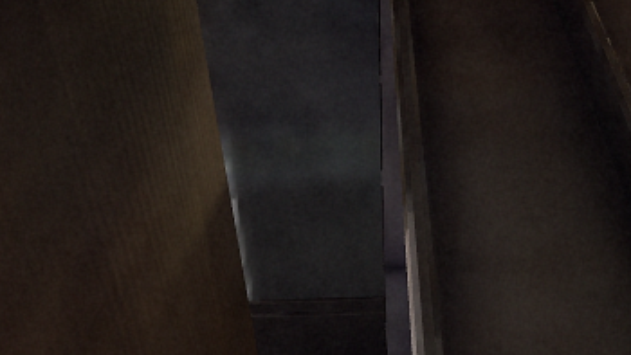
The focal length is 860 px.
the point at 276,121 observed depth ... 32.8 inches
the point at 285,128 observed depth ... 33.1 inches
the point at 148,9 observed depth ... 22.6 inches
